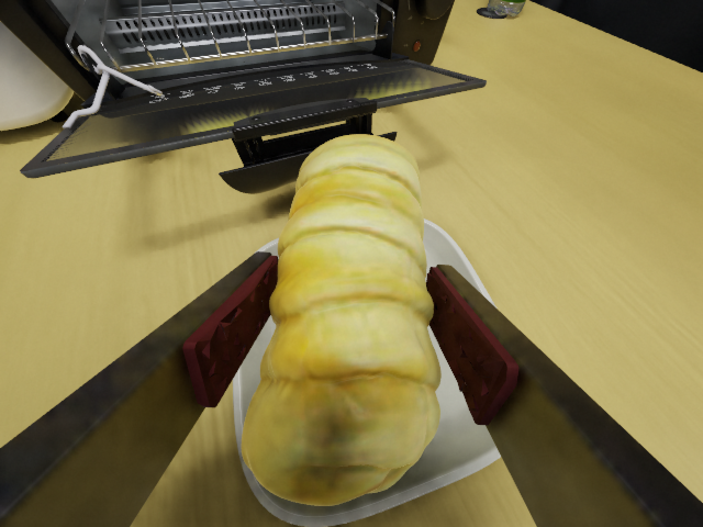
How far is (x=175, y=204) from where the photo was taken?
16.9 centimetres

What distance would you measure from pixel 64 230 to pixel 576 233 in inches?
15.57

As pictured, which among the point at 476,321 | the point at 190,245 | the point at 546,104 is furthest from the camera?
the point at 546,104

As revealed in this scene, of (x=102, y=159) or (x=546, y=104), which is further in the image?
(x=546, y=104)

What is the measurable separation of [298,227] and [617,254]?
244 mm

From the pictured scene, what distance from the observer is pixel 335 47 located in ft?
0.834

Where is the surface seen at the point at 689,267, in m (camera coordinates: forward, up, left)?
(0.159, -0.003, -0.257)

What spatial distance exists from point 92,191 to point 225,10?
0.229 meters

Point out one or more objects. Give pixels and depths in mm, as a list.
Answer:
- yellow bread roll (346,423): 44 mm

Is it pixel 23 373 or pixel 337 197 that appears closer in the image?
pixel 337 197

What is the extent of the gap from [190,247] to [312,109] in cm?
12.6

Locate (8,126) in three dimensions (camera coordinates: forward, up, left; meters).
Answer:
(0.186, 0.122, 0.305)

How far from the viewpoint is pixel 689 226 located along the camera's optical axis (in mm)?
178

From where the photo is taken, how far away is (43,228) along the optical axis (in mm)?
154

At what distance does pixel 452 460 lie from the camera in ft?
0.304

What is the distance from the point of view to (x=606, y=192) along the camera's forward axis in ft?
0.635

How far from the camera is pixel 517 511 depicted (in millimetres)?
95

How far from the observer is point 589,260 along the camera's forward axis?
0.520ft
